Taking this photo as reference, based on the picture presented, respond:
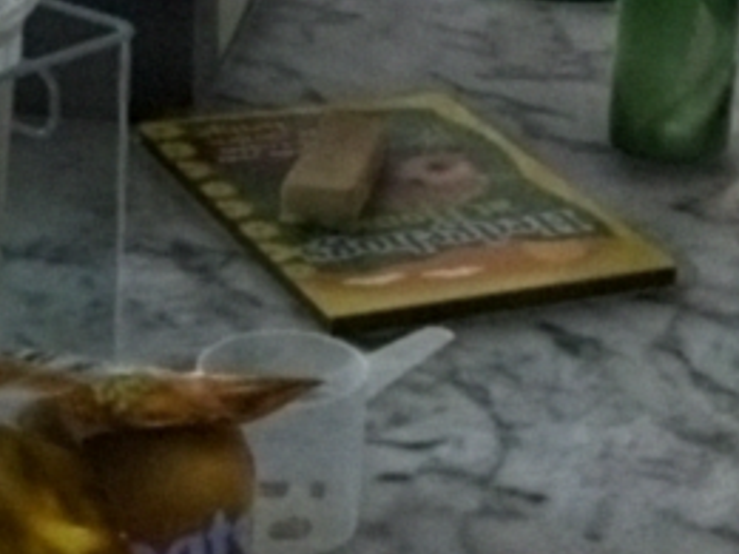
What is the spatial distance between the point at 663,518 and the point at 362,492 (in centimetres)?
8.5

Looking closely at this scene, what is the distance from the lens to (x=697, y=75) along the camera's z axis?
92.7 centimetres

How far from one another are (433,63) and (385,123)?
147 mm

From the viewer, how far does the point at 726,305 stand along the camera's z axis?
0.828 metres

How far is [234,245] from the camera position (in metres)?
0.856

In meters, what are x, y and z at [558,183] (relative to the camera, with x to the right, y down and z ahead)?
(0.070, -0.035, 0.901)

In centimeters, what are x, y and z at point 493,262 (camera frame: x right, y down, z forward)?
(4.2, -0.5, 83.1)

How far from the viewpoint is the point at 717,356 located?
2.595 feet

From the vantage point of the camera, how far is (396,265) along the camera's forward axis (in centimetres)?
82.5

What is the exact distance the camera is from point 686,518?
692 mm

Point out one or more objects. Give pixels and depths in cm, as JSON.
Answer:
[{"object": "hedgehog book", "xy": [399, 265], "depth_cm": 82.5}, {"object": "orange snack bag", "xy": [83, 535], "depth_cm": 54.0}, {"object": "wooden block", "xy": [331, 194], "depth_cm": 84.5}]

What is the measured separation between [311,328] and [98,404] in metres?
0.241

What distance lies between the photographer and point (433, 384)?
0.763 meters

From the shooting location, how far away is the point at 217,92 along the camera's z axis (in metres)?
1.000

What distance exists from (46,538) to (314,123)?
426 mm
